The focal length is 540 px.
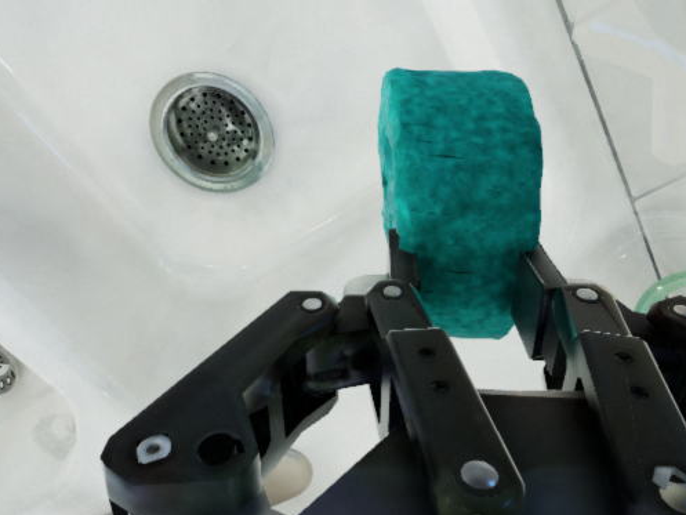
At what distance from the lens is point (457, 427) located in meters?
0.08

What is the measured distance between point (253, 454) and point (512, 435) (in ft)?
0.14

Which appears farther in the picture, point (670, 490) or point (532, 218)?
point (532, 218)

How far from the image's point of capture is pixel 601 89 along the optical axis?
285 millimetres

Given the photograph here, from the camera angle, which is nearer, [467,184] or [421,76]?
[467,184]

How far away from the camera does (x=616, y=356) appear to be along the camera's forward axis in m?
0.10

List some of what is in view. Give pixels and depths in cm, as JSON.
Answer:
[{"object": "green scrubber", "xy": [485, 199], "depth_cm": 14.7}, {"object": "drain strainer", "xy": [203, 144], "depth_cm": 53.0}]

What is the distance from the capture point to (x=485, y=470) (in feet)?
0.24

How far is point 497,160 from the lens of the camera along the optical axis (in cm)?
14.8

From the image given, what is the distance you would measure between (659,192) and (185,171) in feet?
1.30

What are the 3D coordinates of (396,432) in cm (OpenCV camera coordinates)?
(0.9, 2.9, 9.0)

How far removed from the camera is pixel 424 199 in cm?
14.8

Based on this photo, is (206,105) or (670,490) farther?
(206,105)

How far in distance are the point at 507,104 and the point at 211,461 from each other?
4.91 inches

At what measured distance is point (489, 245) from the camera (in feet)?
0.48

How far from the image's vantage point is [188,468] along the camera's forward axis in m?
0.08

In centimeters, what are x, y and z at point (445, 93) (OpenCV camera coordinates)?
(3.0, -4.8, 16.0)
